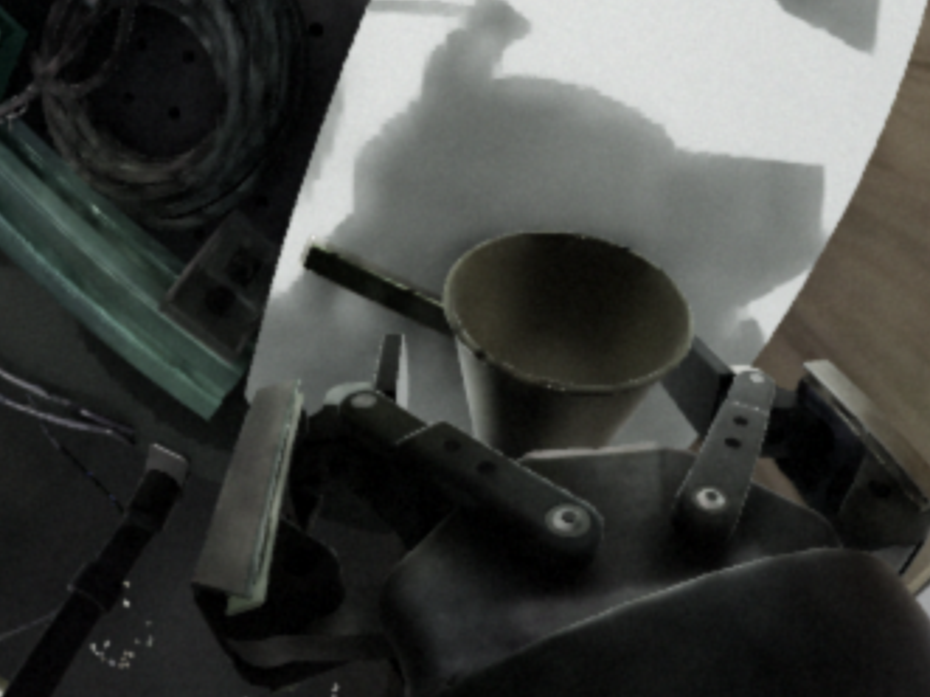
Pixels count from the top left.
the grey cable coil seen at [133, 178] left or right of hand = left
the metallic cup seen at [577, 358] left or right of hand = right
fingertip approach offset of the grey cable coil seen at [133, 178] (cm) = 3.1
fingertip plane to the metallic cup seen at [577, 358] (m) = 0.006
